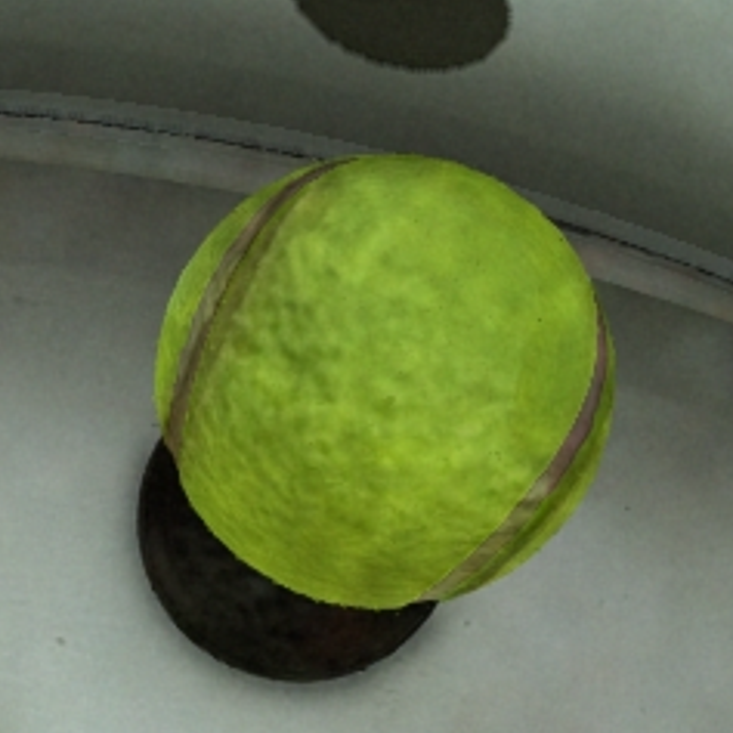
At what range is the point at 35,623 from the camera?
191 mm

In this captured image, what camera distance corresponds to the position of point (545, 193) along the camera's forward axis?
0.239m

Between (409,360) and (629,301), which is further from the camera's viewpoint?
(629,301)

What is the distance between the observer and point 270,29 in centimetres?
19.0

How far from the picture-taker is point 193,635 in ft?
0.636

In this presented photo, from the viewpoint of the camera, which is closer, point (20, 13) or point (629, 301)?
point (20, 13)

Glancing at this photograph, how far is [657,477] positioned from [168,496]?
0.530 ft

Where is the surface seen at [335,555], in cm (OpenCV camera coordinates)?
(-0.3, 2.1, 8.1)

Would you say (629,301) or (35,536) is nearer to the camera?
(35,536)

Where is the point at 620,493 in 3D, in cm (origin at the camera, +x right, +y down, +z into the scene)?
(8.5, 4.1, 23.9)

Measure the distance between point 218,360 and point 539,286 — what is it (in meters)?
0.036

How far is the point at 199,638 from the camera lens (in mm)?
194

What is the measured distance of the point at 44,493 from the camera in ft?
0.670

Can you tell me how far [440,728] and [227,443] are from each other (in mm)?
160

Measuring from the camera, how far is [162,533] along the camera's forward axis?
198mm

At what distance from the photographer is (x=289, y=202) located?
8.5cm

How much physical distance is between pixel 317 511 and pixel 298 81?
164 mm
